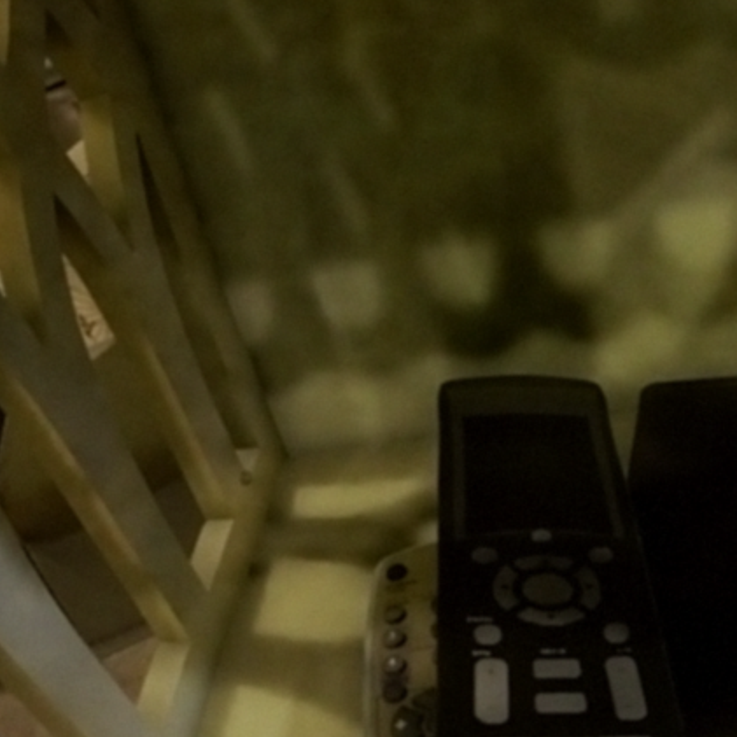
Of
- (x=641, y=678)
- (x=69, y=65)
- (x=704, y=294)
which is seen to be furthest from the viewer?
(x=704, y=294)

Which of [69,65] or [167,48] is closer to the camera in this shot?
[69,65]

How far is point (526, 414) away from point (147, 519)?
0.423 ft

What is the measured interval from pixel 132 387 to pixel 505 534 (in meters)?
1.195

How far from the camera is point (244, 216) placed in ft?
1.005

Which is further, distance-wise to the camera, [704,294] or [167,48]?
[704,294]

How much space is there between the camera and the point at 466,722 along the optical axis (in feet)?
0.551

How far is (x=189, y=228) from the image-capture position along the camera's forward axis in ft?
0.990

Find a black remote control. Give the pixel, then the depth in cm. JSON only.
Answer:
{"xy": [524, 568], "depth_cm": 21.1}

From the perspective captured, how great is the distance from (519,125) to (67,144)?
1.598 meters

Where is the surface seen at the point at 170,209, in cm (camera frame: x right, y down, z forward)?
(-7.0, -5.5, 28.9)

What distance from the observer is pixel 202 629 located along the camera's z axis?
26.5 cm

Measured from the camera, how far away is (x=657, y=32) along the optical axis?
0.816ft

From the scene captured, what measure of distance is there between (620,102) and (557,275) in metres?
0.069

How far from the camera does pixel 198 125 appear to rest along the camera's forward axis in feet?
0.949

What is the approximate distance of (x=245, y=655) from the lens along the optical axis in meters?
0.271

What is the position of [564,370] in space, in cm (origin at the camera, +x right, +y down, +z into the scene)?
(7.6, 0.1, 32.3)

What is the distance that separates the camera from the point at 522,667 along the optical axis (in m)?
0.180
